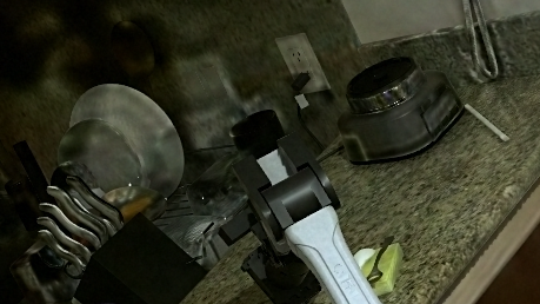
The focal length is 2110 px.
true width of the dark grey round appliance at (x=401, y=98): 0.6ft
